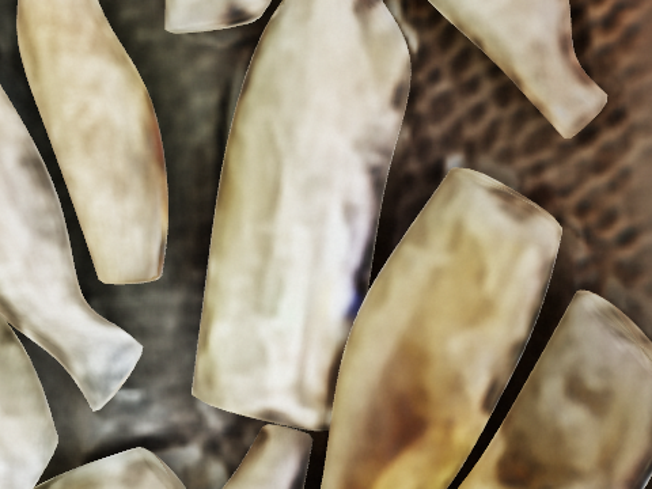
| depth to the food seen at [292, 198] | 0.205 meters. |
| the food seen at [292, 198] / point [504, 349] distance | 0.053 meters. |
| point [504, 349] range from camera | 0.195 meters. |
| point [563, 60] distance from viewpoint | 0.192 meters. |
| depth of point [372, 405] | 0.200 meters. |
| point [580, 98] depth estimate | 0.193 meters. |
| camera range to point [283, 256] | 0.206 meters. |
